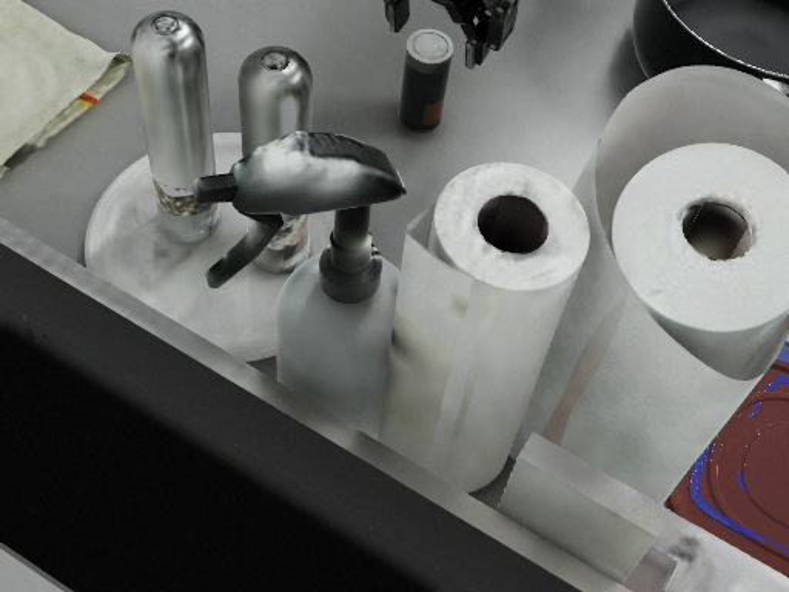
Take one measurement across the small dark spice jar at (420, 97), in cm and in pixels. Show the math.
True size: about 3.9 cm
Edge pixels: (400, 95), (445, 101)
Size in the image = sqrt((445 - 400)^2 + (101 - 95)^2) = 45 px
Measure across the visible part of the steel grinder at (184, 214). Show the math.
True size: about 5.5 cm
Edge pixels: (155, 203), (216, 227)
Size in the image = sqrt((216 - 155)^2 + (227 - 203)^2) = 66 px
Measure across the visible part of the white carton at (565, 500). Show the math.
True size: about 9.0 cm
Edge pixels: (511, 470), (648, 548)
Size in the image = sqrt((648 - 511)^2 + (548 - 470)^2) = 158 px
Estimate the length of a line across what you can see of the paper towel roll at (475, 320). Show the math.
True size: about 9.7 cm
Edge pixels: (397, 290), (548, 349)
Size in the image = sqrt((548 - 397)^2 + (349 - 290)^2) = 162 px
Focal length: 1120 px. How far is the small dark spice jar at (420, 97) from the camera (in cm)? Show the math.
Distance = focal length * true size / size in the image = 1120 * 3.9 / 45 = 97.1 cm
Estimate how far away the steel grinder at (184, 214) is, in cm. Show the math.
Distance = focal length * true size / size in the image = 1120 * 5.5 / 66 = 93.3 cm
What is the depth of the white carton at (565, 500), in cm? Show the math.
Distance = focal length * true size / size in the image = 1120 * 9.0 / 158 = 63.8 cm
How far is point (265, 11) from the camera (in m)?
1.08
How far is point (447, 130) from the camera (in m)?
1.02
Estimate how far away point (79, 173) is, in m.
0.96
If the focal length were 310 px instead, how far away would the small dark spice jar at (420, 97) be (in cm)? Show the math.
Distance = focal length * true size / size in the image = 310 * 3.9 / 45 = 26.9 cm
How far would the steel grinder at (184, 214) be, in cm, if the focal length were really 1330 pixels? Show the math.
Distance = focal length * true size / size in the image = 1330 * 5.5 / 66 = 110.8 cm
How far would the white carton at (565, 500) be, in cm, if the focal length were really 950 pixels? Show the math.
Distance = focal length * true size / size in the image = 950 * 9.0 / 158 = 54.1 cm
